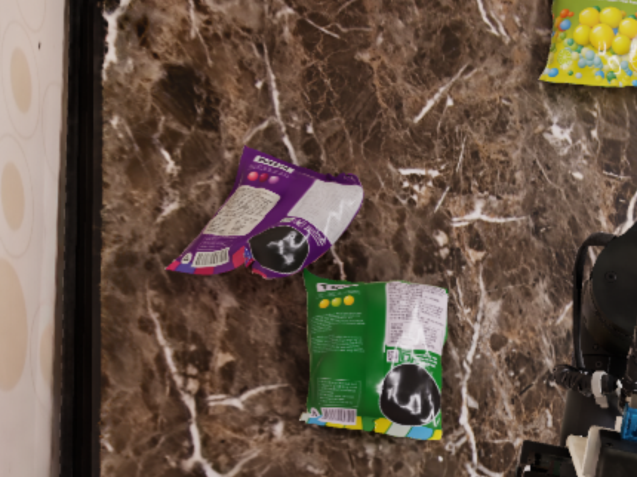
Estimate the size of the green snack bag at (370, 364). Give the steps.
Real span ≈ 12.6 cm
Edges: (367, 430), (376, 281)
Span in the image = √((376 - 367)² + (430 - 281)²) = 149 px
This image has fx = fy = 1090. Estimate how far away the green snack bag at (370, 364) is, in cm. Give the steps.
Depth = focal length · real span / span in the image = 1090 · 12.6 / 149 = 92.2 cm
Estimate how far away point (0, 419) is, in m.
0.843
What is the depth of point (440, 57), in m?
1.107
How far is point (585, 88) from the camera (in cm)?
110.0
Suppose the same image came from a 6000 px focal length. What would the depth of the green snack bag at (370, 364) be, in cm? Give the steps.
Depth = focal length · real span / span in the image = 6000 · 12.6 / 149 = 507.4 cm
